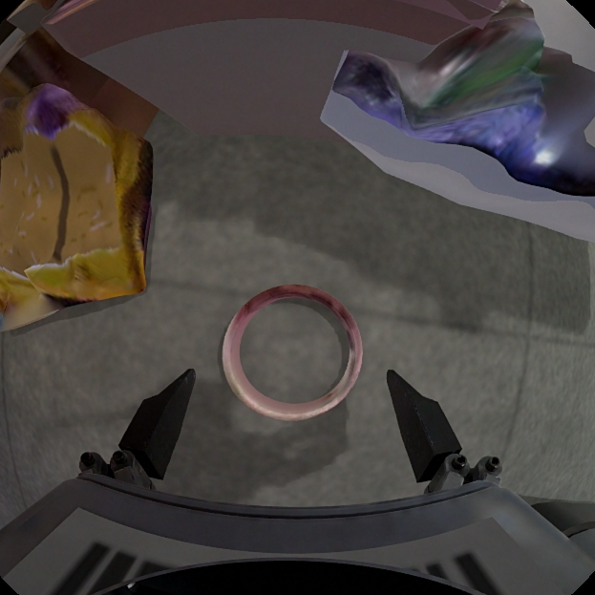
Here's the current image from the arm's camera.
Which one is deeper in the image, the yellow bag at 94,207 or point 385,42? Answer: Between the yellow bag at 94,207 and point 385,42, the one that lies farther from the camera is the yellow bag at 94,207.
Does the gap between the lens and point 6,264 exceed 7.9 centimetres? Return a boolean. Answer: True
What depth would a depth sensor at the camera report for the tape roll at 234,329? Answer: The tape roll at 234,329 lies at roughly 14.8 centimetres from the camera.
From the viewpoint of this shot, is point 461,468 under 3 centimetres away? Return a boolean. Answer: False
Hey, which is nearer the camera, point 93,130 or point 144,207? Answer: Of point 144,207 and point 93,130, the one nearer the lens is point 93,130.
